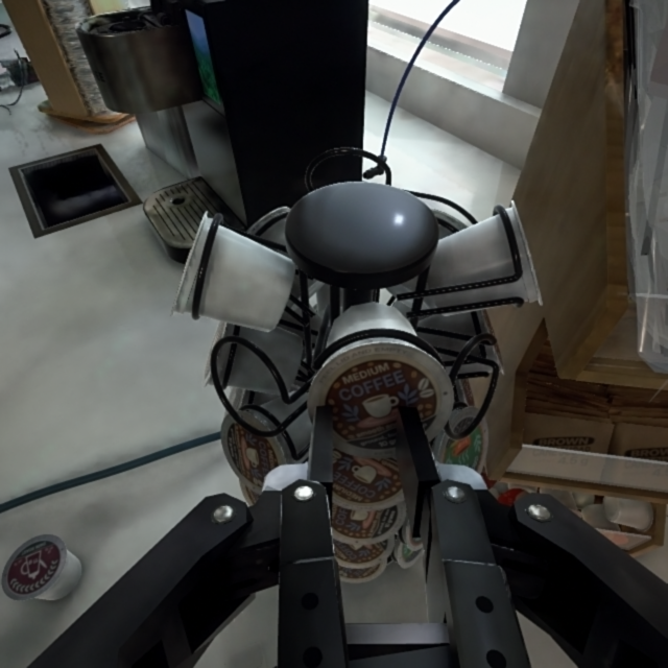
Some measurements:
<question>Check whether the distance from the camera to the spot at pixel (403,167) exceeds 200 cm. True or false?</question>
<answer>False</answer>
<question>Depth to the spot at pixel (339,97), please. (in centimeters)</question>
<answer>62.1 cm</answer>
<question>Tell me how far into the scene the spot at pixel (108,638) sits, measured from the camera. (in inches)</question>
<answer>2.9 in</answer>
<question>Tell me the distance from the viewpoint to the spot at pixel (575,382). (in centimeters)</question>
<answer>31.4 cm</answer>
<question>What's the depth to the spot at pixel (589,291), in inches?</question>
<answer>7.5 in</answer>
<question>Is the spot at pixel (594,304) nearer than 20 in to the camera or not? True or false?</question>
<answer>True</answer>
